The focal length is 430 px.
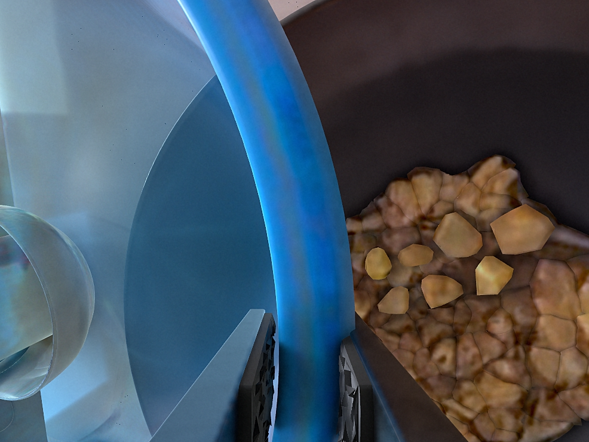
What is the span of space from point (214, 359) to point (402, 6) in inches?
10.72

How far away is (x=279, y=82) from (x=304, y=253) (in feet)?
0.109

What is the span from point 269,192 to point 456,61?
271 mm

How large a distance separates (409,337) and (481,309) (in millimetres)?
77

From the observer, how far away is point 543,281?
1.235 feet

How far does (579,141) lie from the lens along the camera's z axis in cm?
31.6

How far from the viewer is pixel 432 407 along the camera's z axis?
5.5 centimetres

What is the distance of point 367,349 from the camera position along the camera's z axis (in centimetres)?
7.9

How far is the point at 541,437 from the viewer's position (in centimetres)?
39.3

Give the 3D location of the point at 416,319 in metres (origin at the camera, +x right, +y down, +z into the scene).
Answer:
(0.124, 0.100, 0.435)

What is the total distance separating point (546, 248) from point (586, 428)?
0.561ft

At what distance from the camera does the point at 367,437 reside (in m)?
0.062

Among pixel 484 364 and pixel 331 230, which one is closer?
pixel 331 230

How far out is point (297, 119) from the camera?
0.083m

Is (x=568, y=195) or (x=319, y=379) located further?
(x=568, y=195)

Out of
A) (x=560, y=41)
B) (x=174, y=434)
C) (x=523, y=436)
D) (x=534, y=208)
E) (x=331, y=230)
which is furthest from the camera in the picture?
(x=523, y=436)

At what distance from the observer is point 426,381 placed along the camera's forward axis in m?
0.444

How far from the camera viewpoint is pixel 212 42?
0.285 ft

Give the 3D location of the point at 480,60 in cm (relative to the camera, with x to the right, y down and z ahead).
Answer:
(12.9, -11.1, 29.9)

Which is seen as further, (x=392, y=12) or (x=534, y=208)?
(x=534, y=208)

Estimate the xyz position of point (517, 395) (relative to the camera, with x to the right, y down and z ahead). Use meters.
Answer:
(0.208, 0.162, 0.399)

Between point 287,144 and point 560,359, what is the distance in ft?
1.338

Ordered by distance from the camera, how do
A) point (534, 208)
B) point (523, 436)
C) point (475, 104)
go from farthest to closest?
point (523, 436) → point (534, 208) → point (475, 104)
